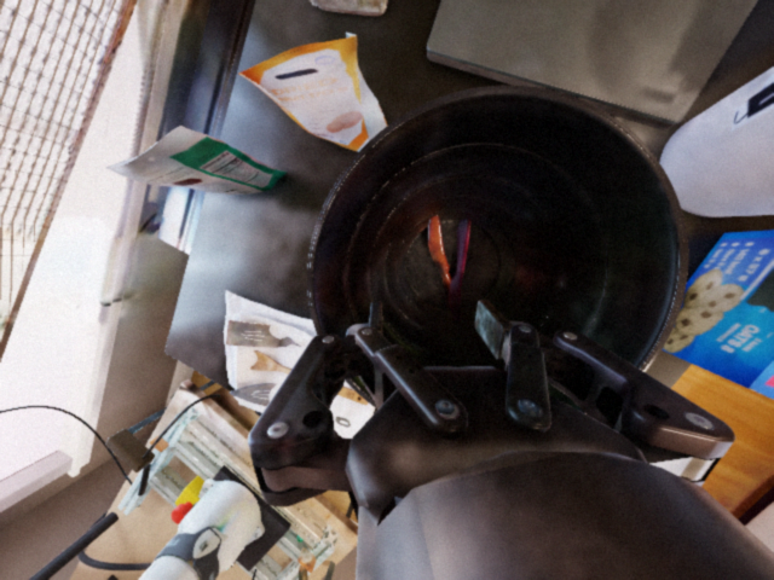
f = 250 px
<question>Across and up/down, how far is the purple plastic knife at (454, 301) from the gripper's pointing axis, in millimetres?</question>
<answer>right: 91 millimetres, then down: 97 millimetres</answer>
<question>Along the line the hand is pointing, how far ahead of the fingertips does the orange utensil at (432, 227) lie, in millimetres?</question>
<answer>263 millimetres</answer>
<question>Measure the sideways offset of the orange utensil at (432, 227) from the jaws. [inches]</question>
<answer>right: 2.1 inches</answer>
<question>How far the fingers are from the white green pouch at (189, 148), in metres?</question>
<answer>0.375 metres</answer>
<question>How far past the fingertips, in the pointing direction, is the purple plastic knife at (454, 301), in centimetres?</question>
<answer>22.5 centimetres</answer>
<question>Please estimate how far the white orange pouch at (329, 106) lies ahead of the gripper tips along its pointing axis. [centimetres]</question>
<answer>27.9 centimetres</answer>
